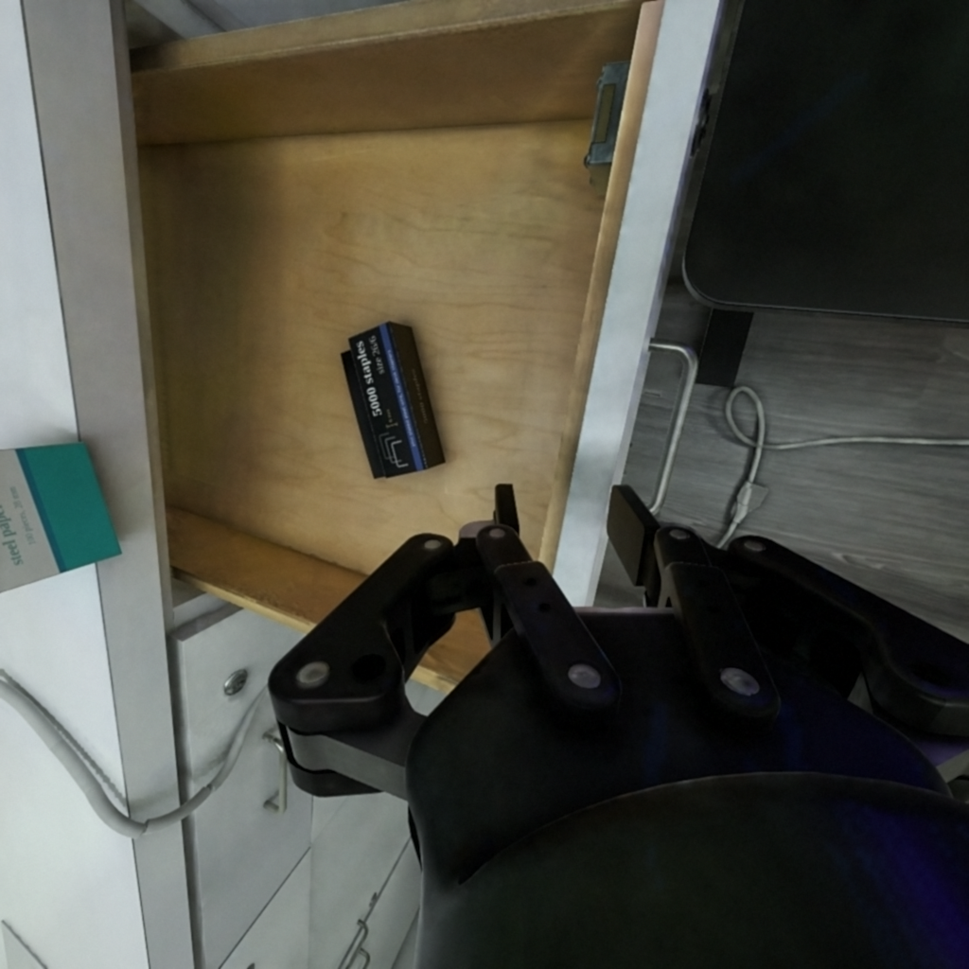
Move the jaws to point at pixel (91, 167): how far each way? (Unit: centimeters) Roughly is fine.
25 left, 14 up
Please say distance from gripper finger tip until pixel (966, 62). (Unit: centimeters) Roughly is fine. Digits only.
21
Estimate the left/right move needed to align the gripper with pixel (208, 500). (Unit: centimeters) Roughly is fine.
33 left
How far must the jaws travel forward to reach the level of pixel (91, 167)? (Unit: centimeters) Roughly is fine. Digits only.
13
What's the approach distance from the fingertips to pixel (208, 500)? (Unit: centimeters) Roughly is fine. Digits only.
26
